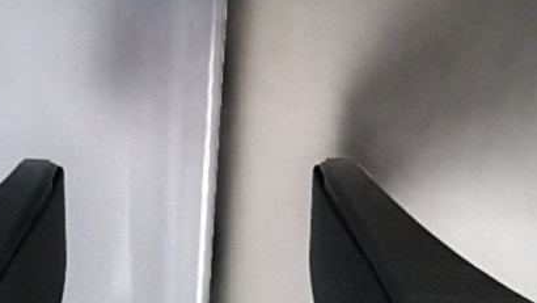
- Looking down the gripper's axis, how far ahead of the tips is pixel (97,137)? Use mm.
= 28
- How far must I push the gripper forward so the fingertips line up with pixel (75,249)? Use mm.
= 31
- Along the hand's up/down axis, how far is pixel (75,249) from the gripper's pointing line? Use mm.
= 31 down
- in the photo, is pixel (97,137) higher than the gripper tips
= yes
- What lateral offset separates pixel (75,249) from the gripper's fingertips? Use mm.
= 26 to the left
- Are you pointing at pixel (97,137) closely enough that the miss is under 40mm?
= yes
